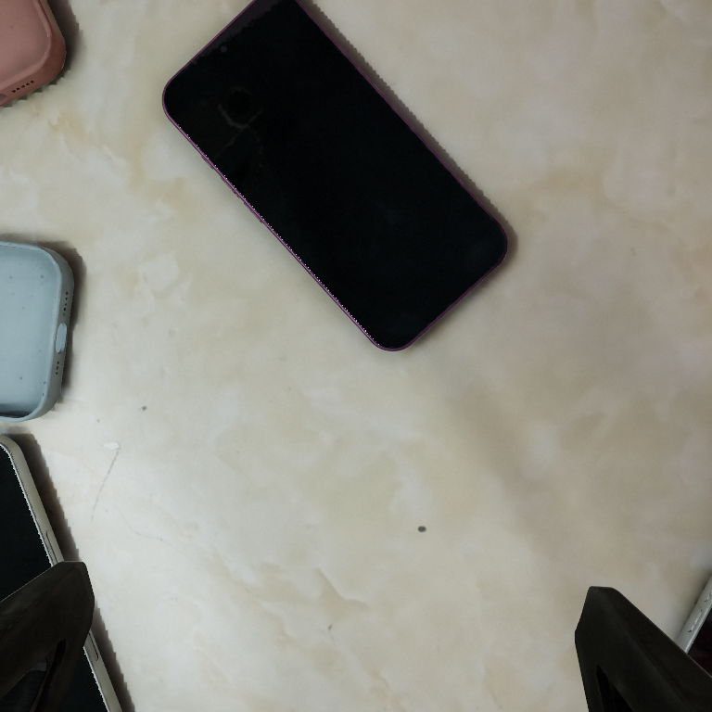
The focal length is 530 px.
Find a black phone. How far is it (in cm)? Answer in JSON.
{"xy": [373, 230], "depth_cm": 21.7}
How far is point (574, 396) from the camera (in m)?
0.225
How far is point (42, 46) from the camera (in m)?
0.225
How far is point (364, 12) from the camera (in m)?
0.225
